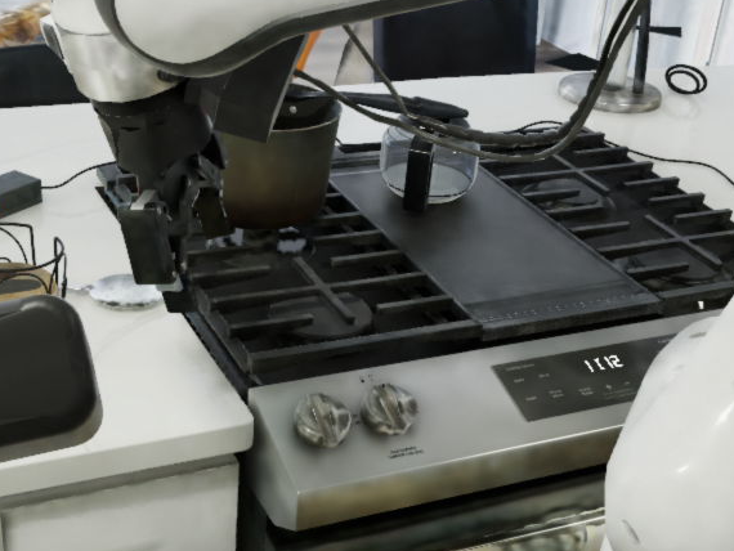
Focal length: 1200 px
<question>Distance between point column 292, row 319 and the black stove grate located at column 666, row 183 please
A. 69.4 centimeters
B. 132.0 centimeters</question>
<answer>A.</answer>
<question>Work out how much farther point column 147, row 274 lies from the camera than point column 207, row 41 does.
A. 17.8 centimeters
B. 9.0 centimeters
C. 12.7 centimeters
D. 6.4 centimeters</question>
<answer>A.</answer>
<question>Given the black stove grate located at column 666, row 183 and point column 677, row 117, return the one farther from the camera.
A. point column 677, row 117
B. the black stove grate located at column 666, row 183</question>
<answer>A.</answer>
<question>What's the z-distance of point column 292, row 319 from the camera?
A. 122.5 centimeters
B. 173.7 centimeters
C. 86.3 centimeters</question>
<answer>A.</answer>
